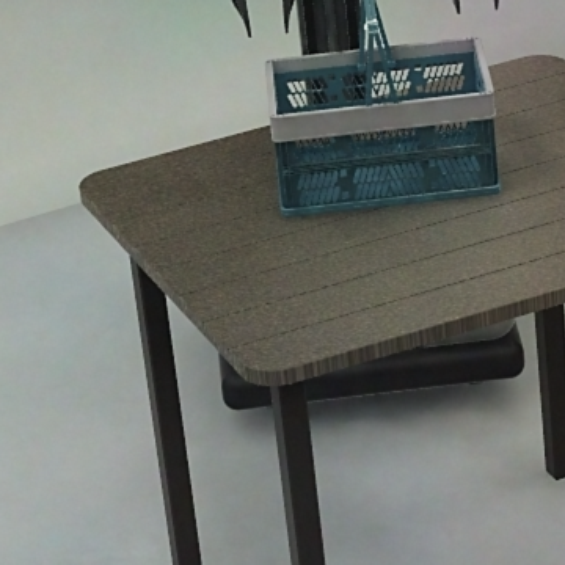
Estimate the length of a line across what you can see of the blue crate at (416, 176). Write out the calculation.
True size ≈ 29.9 cm
Edges: (270, 114), (494, 90)
Apparent size = √((494 - 270)² + (114 - 90)²) = 225 px
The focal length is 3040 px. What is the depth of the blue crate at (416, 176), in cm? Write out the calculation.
Distance = focal length · true size / apparent size = 3040 · 29.9 / 225 = 404.0 cm
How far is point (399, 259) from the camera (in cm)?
393.3
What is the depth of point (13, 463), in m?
4.92
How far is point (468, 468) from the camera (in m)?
4.75
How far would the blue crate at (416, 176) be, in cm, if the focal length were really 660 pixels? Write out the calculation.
Distance = focal length · true size / apparent size = 660 · 29.9 / 225 = 87.7 cm
